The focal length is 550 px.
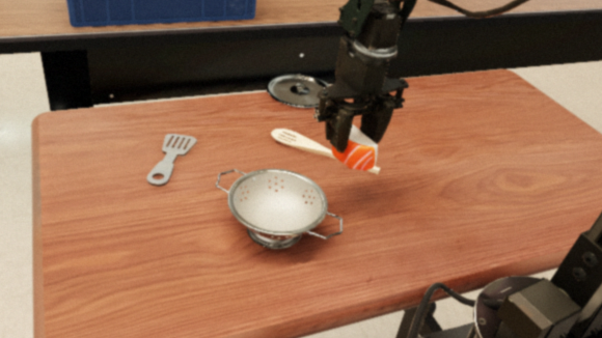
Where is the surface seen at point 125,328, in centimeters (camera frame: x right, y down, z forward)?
(-14.2, 12.9, 44.5)

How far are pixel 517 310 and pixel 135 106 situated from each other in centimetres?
53.7

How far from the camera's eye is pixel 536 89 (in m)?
0.895

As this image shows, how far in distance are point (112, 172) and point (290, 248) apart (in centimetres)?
21.8

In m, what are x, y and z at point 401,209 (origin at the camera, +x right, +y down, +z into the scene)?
(0.110, 0.045, 0.608)

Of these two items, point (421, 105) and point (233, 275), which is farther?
point (421, 105)

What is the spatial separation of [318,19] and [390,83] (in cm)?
27.4

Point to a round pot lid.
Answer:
(281,90)

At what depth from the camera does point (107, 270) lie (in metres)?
0.491

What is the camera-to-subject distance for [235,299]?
0.482 meters

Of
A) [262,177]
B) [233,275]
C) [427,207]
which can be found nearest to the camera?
[233,275]

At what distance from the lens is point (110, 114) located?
69.3 cm

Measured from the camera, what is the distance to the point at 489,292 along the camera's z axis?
0.413 metres

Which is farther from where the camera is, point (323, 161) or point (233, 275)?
point (323, 161)

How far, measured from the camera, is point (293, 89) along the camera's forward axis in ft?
2.607

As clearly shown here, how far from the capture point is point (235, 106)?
2.443 ft

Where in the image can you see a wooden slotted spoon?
[302,141]

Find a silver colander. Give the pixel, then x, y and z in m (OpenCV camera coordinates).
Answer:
(285,219), at (-0.015, 0.051, 0.557)

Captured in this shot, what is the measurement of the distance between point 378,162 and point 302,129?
11.0 centimetres

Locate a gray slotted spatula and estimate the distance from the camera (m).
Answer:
[161, 168], 0.611 m

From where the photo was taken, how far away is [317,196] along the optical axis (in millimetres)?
553
